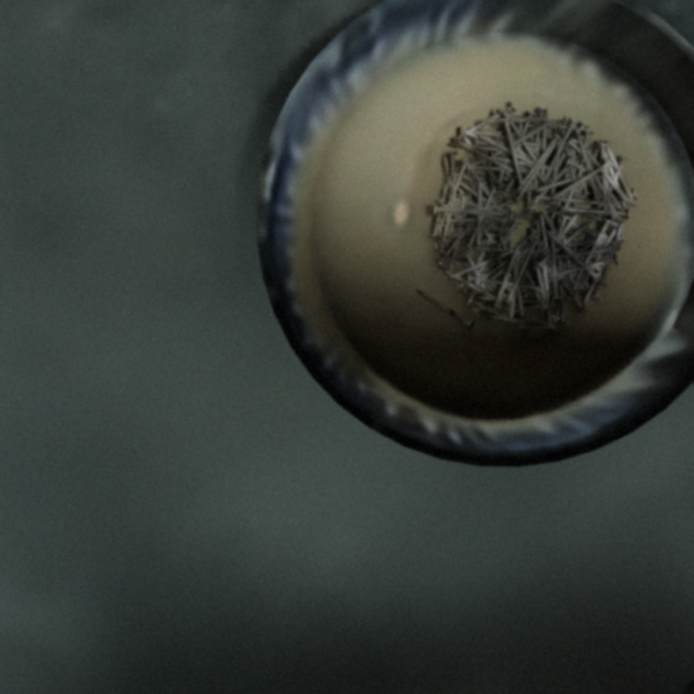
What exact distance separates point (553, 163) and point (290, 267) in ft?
0.196

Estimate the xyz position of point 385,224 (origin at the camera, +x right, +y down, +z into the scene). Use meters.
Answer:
(0.008, -0.027, 0.274)

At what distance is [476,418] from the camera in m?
0.270

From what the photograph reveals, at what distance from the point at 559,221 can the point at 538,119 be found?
0.072 feet

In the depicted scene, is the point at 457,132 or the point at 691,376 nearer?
the point at 691,376

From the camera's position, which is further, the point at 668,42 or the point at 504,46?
the point at 504,46

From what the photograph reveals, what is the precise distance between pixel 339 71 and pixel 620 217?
0.219ft

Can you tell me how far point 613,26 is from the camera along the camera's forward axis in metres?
0.256

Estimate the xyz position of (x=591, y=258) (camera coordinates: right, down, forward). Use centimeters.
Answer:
(5.1, -1.9, 26.4)

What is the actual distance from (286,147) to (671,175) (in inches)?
3.19

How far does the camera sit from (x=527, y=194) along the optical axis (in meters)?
0.266

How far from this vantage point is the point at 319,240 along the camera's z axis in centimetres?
27.7

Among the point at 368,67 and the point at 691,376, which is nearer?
the point at 691,376

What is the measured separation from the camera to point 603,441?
250 millimetres

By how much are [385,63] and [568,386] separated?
80 mm

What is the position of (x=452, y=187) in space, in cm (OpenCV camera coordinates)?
(2.2, -3.4, 26.8)

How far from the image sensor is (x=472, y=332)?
0.271 metres

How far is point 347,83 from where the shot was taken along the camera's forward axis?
0.269m

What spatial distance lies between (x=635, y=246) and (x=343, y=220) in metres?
0.063

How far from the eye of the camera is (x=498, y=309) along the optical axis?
10.53 inches

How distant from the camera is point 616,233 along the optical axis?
26.3cm
